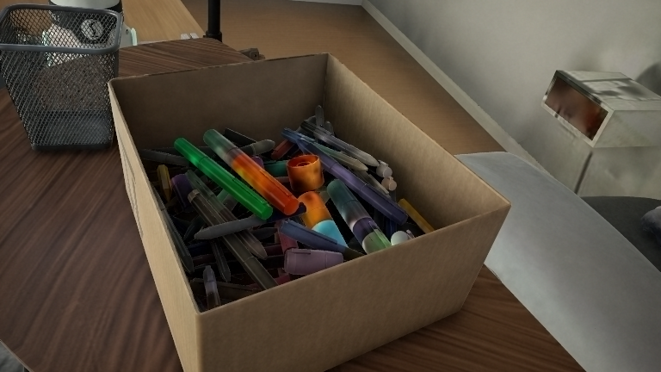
Prompt: How much distance separates the camera from the orange cap seen at x=302, y=169?
Response: I'd say 35.1 cm.

Prompt: For this image, is the camera closer to the mesh basket seen at x=100, y=139 or not, when compared with the orange-capped highlighter seen at x=224, y=149? Answer yes or no.
Response: No.

Prompt: Estimate how far from the lens the spot at x=68, y=323 is.
Response: Its depth is about 31.2 cm.

Prompt: The spot at x=356, y=128 vs the spot at x=338, y=201: is the first one farther from the camera? Answer yes or no.
Response: Yes.

Prompt: In this picture, how far from the camera is the spot at x=226, y=311?
Response: Roughly 21.5 cm.

